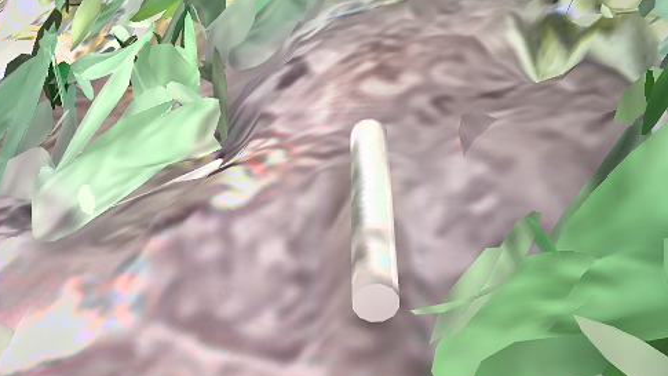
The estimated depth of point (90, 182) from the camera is 42.0 cm.
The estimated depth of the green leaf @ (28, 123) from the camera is 50.3 cm.
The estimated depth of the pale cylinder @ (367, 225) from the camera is 31.0 cm.
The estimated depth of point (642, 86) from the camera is 32.3 cm.
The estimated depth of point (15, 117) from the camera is 51.7 cm.
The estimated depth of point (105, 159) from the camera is 43.2 cm.
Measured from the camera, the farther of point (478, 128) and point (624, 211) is point (478, 128).
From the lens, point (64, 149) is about 48.8 cm away.
